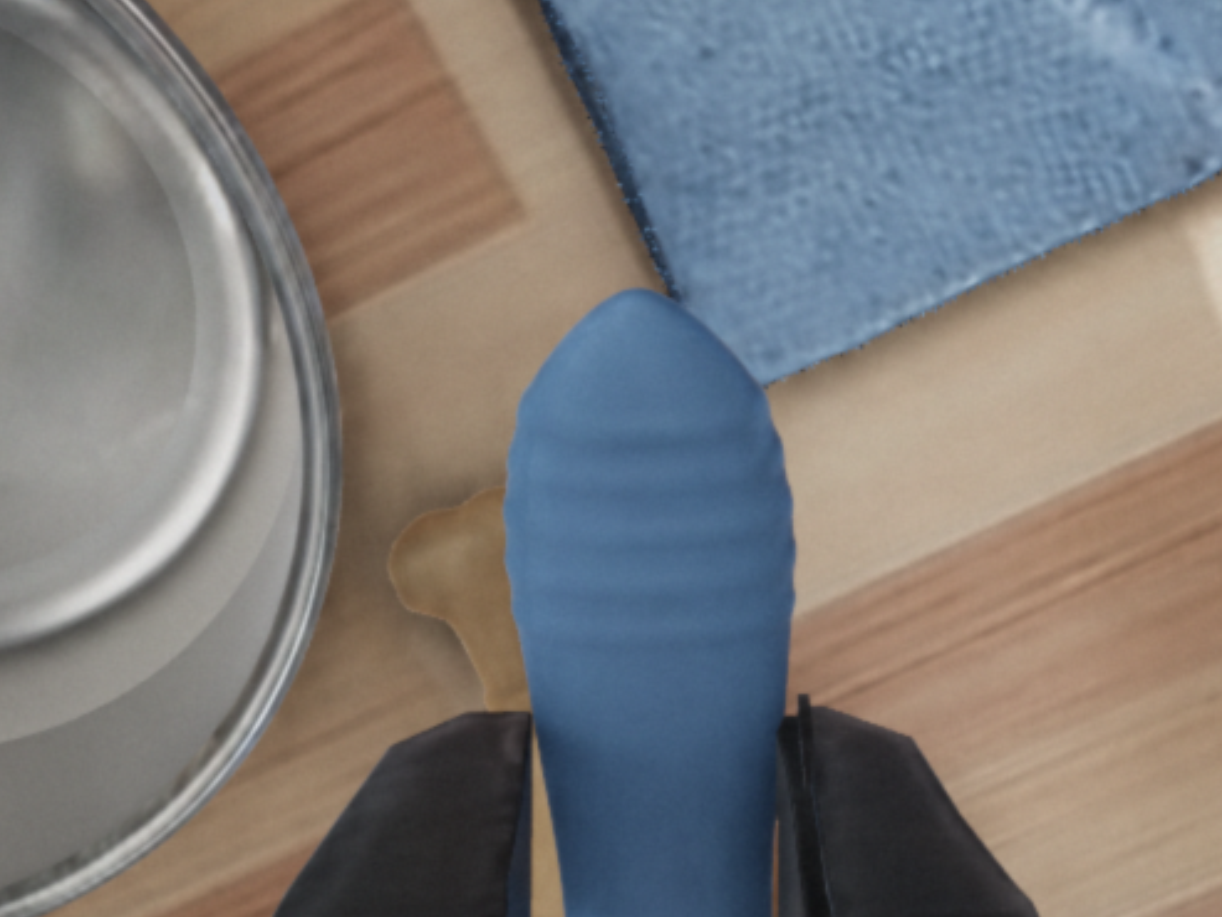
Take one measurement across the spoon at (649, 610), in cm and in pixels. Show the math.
Physical size ≈ 2.2 cm
Endpoints: (510, 610), (792, 610)
Apparent size = 792 − 510 = 282 px
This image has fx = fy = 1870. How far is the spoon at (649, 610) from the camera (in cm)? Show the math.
Distance from the camera = focal length × physical size ÷ apparent size = 1870 × 2.2 ÷ 282 = 14.6 cm
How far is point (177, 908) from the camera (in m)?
0.248
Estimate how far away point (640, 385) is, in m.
0.128
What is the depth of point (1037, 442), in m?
0.227
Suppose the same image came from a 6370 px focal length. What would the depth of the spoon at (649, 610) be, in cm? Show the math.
Distance from the camera = focal length × physical size ÷ apparent size = 6370 × 2.2 ÷ 282 = 49.7 cm
